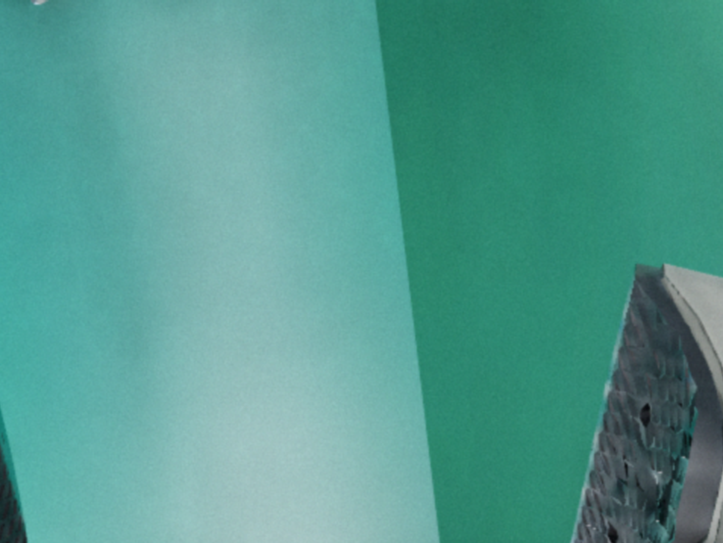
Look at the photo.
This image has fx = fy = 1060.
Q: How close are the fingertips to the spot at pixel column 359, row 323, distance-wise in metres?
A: 0.09 meters
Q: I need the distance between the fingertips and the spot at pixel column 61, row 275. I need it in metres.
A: 0.10 meters
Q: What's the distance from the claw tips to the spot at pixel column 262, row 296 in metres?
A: 0.09 meters
